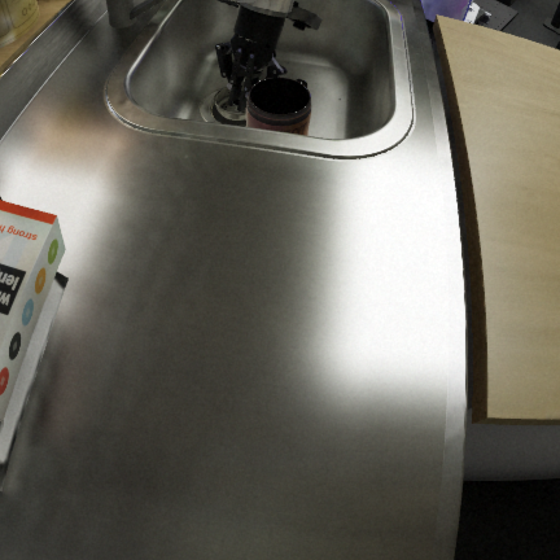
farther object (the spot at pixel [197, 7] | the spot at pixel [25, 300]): The spot at pixel [197, 7]
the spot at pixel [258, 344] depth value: 35 cm
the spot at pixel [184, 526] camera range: 28 cm
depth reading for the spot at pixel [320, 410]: 33 cm
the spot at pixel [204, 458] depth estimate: 31 cm
